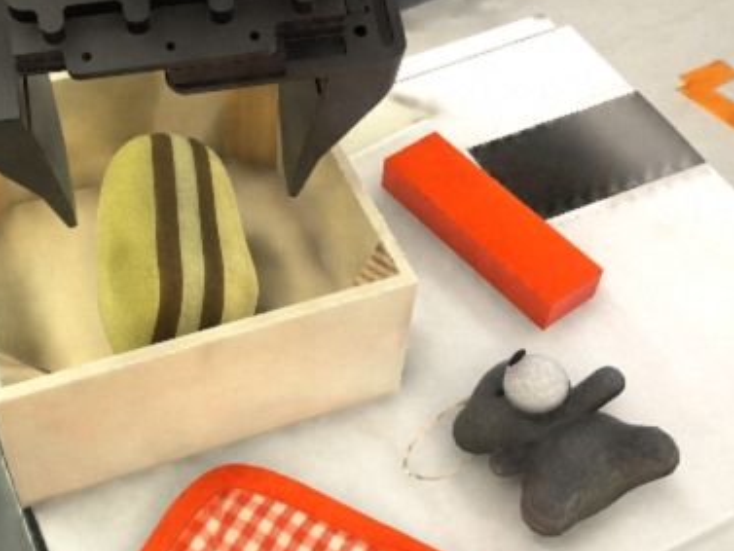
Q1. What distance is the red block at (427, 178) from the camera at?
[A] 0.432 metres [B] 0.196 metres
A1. A

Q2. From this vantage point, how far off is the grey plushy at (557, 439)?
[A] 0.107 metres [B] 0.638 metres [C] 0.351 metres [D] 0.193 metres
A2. C

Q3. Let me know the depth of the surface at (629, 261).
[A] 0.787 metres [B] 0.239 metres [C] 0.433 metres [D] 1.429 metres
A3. C

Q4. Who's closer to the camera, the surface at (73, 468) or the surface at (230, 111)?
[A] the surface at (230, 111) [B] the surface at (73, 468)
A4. B

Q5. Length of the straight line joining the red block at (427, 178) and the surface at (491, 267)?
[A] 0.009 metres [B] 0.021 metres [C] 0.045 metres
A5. C

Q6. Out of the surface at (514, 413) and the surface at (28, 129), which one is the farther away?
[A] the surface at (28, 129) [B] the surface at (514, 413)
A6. B

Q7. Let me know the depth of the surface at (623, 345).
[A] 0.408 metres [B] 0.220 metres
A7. A

